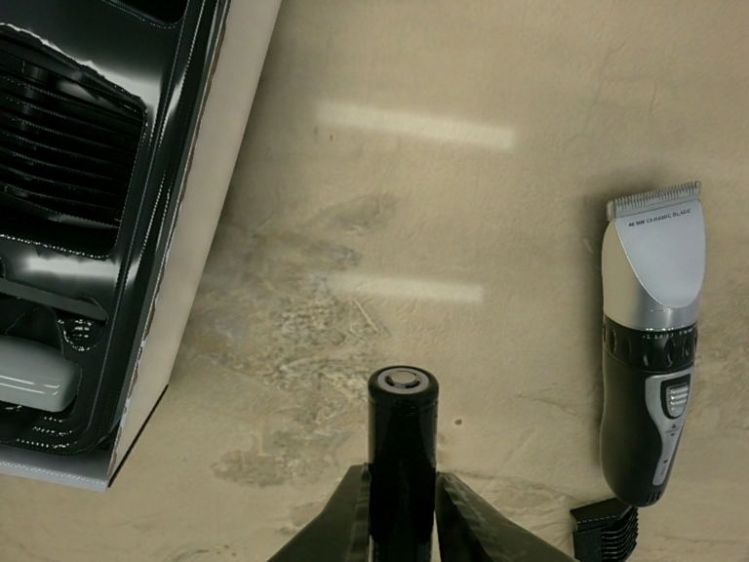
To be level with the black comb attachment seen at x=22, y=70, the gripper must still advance 55 millimetres.
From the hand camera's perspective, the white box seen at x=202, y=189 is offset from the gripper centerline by 64 millimetres up.
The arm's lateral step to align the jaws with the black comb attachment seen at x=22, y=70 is 107 millimetres to the left.
